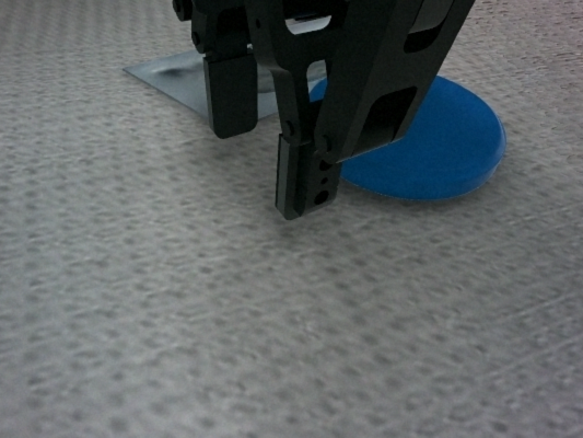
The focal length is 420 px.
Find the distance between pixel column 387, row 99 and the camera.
11.7 centimetres.
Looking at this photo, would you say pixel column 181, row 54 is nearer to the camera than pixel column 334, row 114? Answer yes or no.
No.
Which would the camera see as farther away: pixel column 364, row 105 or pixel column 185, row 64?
Pixel column 185, row 64.
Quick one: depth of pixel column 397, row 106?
11.5 centimetres.
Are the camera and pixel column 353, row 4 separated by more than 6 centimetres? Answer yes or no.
Yes.
